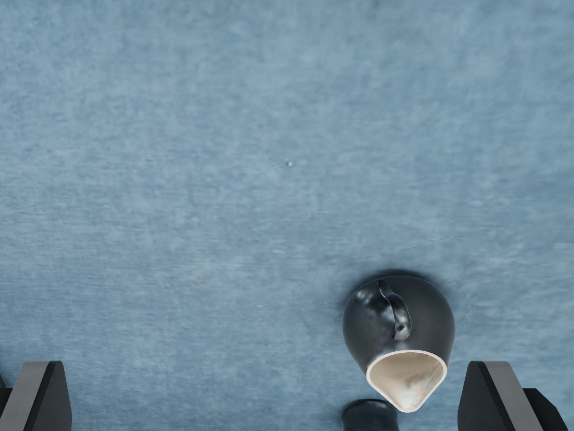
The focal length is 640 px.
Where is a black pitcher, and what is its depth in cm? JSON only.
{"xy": [397, 345], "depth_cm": 47.5}
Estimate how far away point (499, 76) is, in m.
0.403
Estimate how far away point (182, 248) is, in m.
0.511
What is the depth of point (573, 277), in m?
0.518
